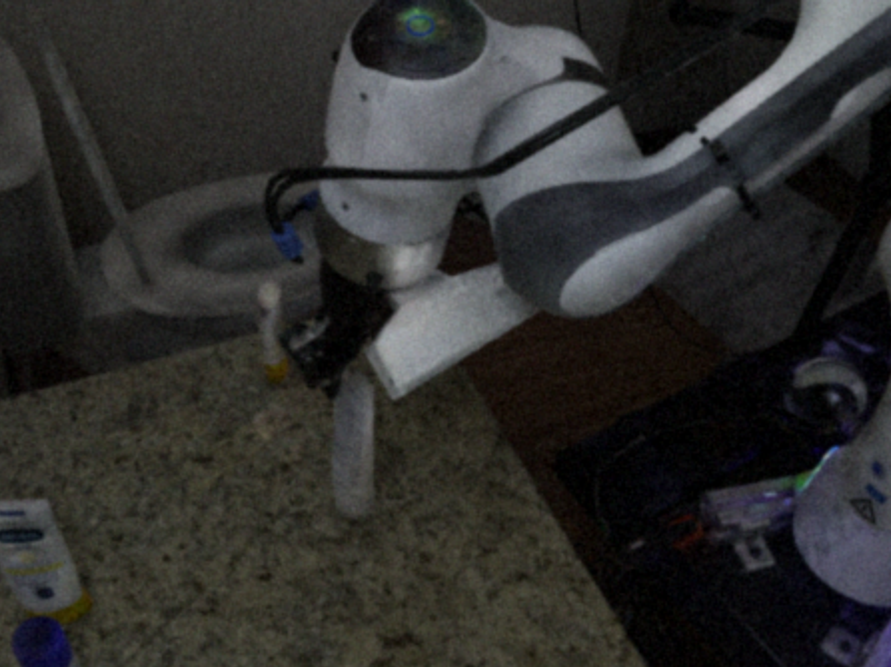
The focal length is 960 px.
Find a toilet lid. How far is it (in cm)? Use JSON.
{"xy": [114, 210], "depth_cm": 147.0}
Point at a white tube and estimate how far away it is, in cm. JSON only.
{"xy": [6, 524], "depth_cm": 73.1}
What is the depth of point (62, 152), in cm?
206.6
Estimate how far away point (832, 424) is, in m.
1.06
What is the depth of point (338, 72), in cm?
51.4
